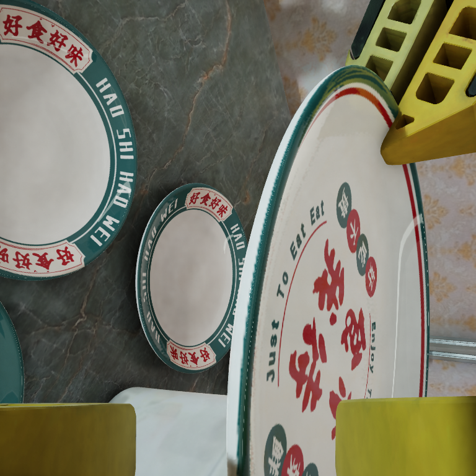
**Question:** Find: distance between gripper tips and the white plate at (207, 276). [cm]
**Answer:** 40.9 centimetres

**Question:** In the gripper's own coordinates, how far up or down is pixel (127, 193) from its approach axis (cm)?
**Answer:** 6.0 centimetres up

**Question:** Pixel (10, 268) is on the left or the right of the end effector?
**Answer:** Left

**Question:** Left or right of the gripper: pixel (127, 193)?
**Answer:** Left

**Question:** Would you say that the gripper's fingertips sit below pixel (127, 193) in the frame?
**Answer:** Yes

